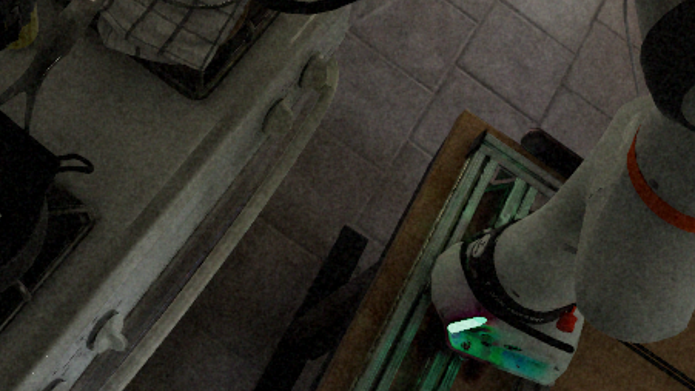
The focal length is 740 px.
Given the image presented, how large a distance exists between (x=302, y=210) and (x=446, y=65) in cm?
64.7

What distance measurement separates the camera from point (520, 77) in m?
2.221

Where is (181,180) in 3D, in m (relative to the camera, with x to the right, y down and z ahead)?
(-0.181, -0.016, 0.796)

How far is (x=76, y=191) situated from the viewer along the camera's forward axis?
763 mm

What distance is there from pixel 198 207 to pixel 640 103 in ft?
1.628

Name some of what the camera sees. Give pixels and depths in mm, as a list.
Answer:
- burner knob (278,113): 924 mm

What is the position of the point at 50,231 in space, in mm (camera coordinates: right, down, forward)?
(-313, 38, 762)

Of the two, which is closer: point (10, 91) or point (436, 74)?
point (10, 91)

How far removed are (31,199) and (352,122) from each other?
4.575 feet

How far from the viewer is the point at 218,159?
2.749 ft

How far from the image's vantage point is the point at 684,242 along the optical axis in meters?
0.610

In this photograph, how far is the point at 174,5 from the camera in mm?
803

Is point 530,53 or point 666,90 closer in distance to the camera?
point 666,90

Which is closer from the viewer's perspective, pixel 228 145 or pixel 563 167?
pixel 228 145

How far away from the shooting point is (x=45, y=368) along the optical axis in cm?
69.9

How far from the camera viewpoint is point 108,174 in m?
0.779

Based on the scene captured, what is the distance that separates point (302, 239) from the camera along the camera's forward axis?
181.3cm

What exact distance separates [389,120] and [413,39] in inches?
11.28
